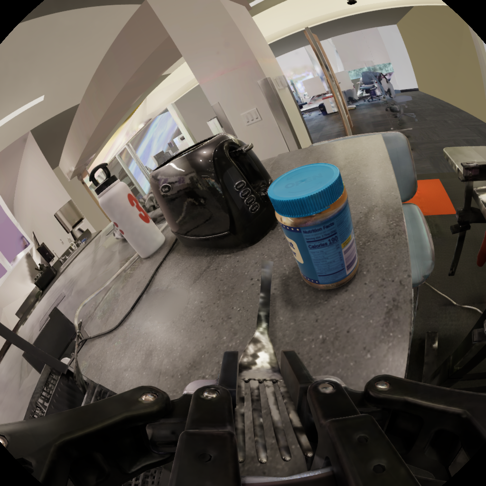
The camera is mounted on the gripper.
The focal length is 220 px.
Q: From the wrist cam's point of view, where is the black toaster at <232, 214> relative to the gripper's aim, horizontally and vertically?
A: Centering the claw on the black toaster at <232, 214> means moving it 24 millimetres left and 131 millimetres up.
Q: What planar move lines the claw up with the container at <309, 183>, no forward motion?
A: For a straight-on approach to the container at <309, 183>, shift the end effector 51 millimetres right and 125 millimetres up.
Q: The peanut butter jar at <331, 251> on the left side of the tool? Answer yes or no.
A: No.
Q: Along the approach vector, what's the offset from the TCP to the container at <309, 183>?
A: Looking down the gripper's axis, the fingertips are behind the container at <309, 183> by 74 millimetres.
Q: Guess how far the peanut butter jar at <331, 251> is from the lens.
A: Along the camera's viewing axis, the peanut butter jar at <331, 251> is 194 millimetres out.
